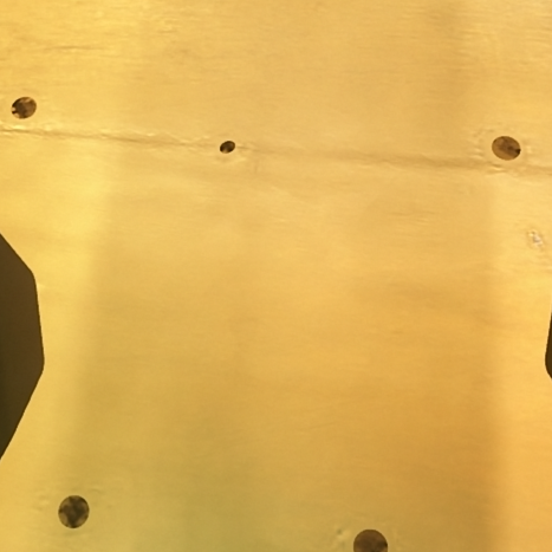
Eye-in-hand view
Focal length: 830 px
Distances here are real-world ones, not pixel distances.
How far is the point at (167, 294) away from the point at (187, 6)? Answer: Around 10.8 cm.
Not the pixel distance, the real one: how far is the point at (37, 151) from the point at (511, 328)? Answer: Around 15.8 cm.
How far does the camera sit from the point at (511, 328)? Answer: Around 24.7 cm.
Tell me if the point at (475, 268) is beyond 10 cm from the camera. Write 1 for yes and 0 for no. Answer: 1
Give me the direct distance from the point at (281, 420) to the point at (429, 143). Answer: Around 10.2 cm.
